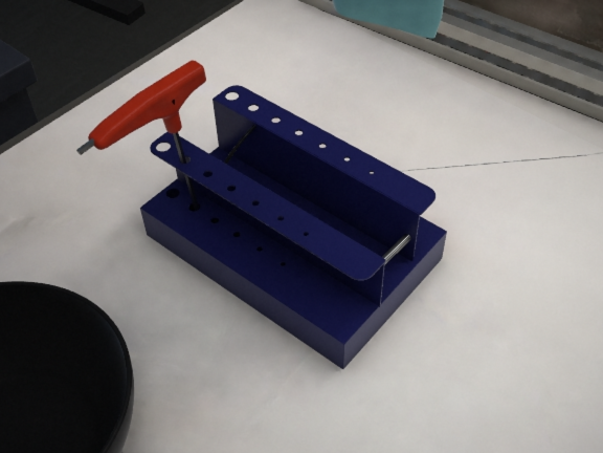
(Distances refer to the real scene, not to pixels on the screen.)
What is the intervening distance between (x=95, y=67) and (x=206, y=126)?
1509mm

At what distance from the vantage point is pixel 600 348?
53.3 cm

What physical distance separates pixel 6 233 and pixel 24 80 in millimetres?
272

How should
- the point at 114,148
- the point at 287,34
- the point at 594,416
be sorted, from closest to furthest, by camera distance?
1. the point at 594,416
2. the point at 114,148
3. the point at 287,34

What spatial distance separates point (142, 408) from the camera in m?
0.511

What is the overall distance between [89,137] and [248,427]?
0.203m

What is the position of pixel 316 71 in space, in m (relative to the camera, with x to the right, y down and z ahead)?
(0.014, -0.144, 0.735)

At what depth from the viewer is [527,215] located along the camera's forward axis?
0.614 m

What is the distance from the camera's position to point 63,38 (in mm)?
2175

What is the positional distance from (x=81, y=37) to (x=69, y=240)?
5.615 ft

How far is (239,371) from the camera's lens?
527mm

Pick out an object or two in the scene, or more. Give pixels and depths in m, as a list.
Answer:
- blue tool holder stand (303, 216): 0.509 m

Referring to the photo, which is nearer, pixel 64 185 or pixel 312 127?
pixel 312 127

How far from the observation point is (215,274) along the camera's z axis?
0.568m

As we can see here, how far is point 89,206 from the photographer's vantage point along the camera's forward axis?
2.062ft

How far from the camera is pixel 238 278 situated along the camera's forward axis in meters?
0.547

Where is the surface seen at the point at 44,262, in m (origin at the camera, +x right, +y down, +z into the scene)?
(-0.190, 0.027, 0.592)

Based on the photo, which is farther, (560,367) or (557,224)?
(557,224)
